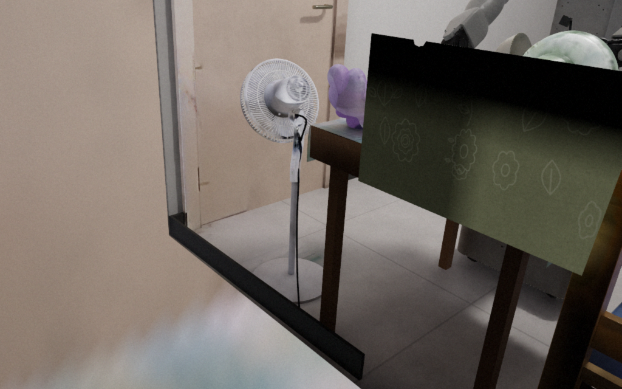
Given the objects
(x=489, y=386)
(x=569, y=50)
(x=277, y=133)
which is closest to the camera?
(x=569, y=50)

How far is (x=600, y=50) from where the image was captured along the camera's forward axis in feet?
3.461

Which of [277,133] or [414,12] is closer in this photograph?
[277,133]

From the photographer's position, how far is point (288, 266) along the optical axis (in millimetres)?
2064

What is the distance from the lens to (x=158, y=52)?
205.4cm

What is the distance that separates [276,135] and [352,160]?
457 mm

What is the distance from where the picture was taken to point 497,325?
48.92 inches

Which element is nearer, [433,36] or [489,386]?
[489,386]

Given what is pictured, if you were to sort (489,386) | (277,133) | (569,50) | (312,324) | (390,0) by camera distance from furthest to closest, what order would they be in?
(390,0) → (277,133) → (312,324) → (489,386) → (569,50)

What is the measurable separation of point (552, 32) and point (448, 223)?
0.821 meters

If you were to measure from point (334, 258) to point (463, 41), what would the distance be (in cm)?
77.4

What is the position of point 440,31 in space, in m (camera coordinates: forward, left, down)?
(3.248, -0.817, -1.023)

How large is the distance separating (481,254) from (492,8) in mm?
1002

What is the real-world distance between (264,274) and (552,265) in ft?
3.642

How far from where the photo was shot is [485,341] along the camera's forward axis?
1281 mm

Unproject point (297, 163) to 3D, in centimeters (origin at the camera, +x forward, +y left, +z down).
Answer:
(186.5, 4.7, -11.1)

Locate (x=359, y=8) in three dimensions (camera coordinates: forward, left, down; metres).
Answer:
(2.712, -0.257, -0.976)

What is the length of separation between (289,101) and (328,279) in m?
0.600

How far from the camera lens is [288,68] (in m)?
1.882

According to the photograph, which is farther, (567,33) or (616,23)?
(616,23)

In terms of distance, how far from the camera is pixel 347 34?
8.906 ft

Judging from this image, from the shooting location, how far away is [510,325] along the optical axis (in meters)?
1.255

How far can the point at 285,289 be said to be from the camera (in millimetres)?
1995
